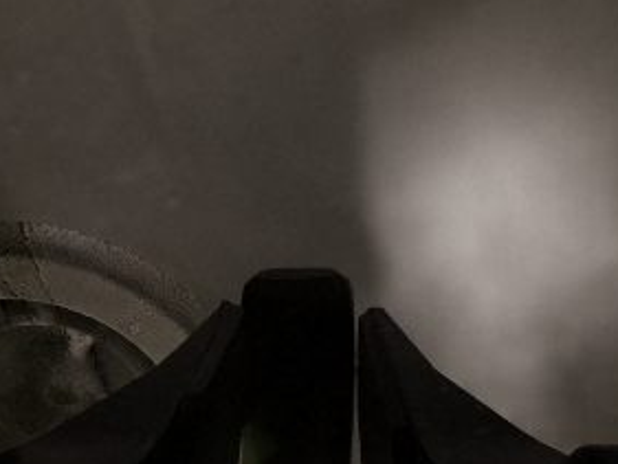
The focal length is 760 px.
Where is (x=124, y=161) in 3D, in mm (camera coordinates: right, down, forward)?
(-41, -16, 171)

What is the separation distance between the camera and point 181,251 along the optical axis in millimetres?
179

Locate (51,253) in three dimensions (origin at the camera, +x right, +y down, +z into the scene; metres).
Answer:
(-0.059, 0.005, 0.178)

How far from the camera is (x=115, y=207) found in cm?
17.5

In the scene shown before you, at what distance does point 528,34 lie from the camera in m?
0.158

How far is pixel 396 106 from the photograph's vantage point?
0.541ft

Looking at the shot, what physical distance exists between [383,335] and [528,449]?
47 mm

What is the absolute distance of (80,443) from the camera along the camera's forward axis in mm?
82

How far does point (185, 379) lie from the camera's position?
103 millimetres

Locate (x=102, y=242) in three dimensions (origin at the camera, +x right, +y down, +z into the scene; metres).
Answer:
(-0.048, 0.002, 0.178)

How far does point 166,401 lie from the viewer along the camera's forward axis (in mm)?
95

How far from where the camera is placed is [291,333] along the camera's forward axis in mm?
142

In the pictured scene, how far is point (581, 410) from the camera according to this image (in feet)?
0.617
